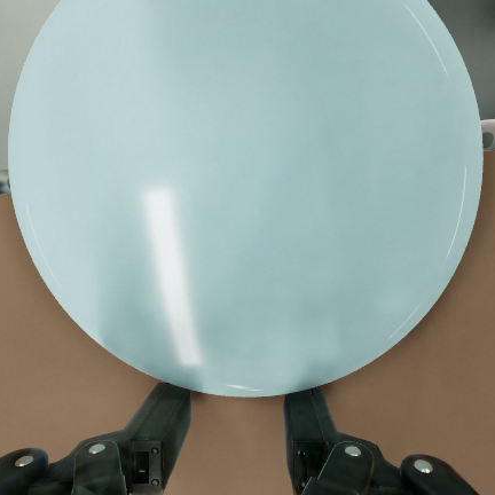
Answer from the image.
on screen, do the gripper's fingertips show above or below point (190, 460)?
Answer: above
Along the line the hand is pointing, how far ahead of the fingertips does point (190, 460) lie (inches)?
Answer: 0.6 inches
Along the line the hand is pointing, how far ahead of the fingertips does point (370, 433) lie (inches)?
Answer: 0.4 inches
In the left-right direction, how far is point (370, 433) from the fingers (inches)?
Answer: right by 2.6 inches
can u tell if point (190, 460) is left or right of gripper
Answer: left
